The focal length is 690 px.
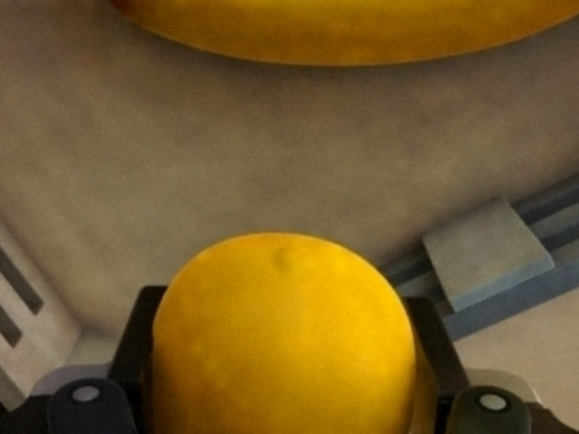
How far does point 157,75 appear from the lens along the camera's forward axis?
0.731ft

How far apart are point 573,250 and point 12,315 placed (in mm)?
175

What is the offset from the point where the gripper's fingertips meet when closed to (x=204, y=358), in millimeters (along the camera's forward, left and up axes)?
(-41, 13, -1)

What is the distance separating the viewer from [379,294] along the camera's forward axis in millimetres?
124

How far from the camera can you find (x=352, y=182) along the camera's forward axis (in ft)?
0.775

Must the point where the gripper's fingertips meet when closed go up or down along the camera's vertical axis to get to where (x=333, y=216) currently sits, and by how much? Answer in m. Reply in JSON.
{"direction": "up", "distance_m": 0.023}

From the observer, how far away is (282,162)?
0.766ft

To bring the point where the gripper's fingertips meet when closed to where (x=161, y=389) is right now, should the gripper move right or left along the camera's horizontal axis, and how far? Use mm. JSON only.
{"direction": "left", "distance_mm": 22}

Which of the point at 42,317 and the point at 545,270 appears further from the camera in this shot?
the point at 42,317

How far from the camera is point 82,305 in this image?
0.836ft

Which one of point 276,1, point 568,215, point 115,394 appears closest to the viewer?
point 115,394

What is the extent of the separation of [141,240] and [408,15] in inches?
4.85

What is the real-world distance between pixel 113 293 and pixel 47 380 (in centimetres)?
13.4

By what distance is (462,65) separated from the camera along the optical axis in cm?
22.1

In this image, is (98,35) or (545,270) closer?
(545,270)

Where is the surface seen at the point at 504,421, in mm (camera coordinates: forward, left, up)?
(106, -33, -31)

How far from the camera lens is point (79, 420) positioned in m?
0.101

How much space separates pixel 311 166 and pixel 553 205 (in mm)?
81

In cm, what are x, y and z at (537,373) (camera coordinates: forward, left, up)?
(27.1, -9.7, -6.1)

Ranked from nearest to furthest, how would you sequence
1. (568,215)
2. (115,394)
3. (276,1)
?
(115,394)
(276,1)
(568,215)

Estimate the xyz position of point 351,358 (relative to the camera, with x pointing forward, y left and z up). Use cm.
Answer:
(11.3, -1.0, -2.3)

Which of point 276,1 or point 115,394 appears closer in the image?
point 115,394

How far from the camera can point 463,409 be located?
0.357 ft

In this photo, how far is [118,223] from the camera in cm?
24.2

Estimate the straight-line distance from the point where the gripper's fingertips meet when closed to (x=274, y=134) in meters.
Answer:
0.089

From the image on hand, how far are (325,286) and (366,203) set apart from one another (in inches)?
4.87

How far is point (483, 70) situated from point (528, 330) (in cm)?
10.4
